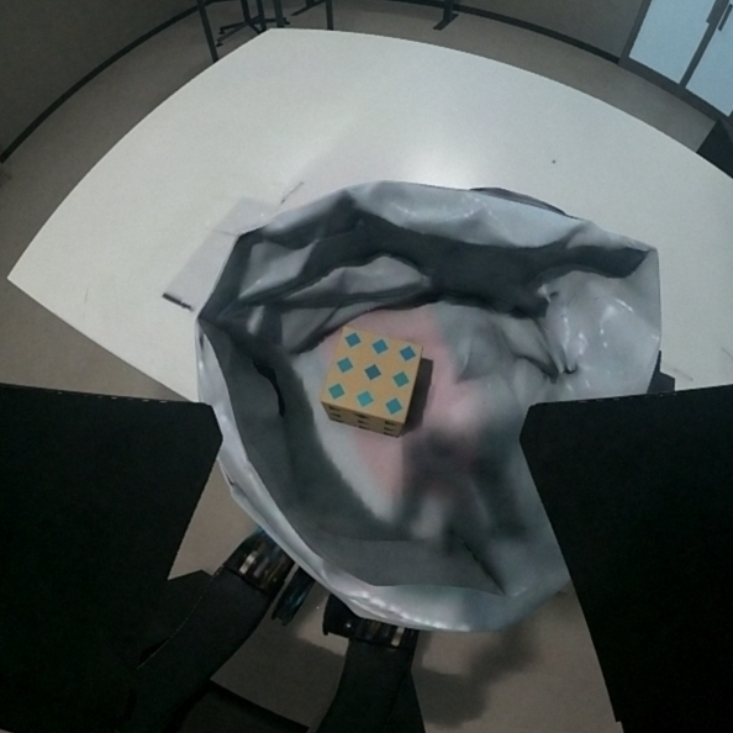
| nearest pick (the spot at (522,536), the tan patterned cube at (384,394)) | the spot at (522,536) |
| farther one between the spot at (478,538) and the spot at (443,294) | the spot at (443,294) |
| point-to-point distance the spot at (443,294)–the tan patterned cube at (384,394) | 5.5 inches |
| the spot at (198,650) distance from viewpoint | 15.1 inches |
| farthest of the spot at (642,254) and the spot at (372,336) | the spot at (372,336) |
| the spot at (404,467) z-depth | 11.4 inches |
